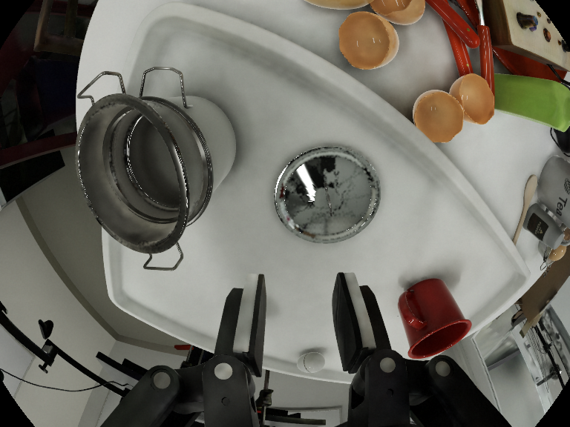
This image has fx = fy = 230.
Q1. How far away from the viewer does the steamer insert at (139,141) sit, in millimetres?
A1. 138 mm

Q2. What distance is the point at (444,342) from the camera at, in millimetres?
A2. 225 mm

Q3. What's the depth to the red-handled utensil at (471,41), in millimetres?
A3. 97 mm

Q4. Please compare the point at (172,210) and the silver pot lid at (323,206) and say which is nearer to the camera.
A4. the point at (172,210)

